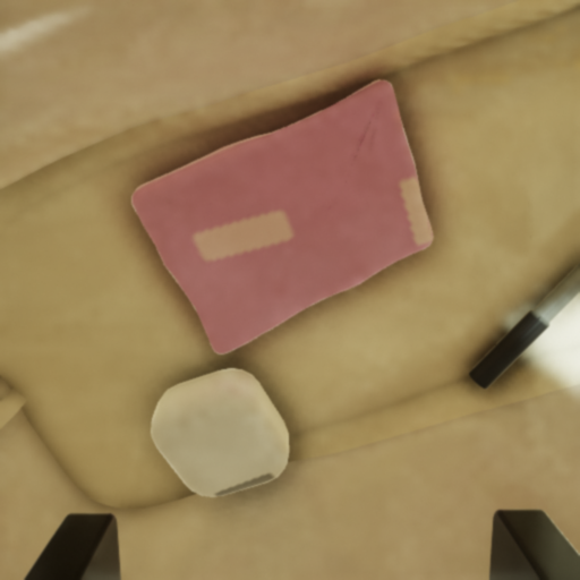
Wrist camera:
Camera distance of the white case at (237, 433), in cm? 17.2 centimetres
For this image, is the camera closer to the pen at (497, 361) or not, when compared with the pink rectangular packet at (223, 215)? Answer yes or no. no
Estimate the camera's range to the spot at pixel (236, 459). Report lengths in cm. 17.5 centimetres
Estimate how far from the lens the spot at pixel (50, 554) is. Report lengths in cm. 7.1 centimetres
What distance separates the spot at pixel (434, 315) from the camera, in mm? 181 millimetres
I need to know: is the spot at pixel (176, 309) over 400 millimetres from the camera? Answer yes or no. no
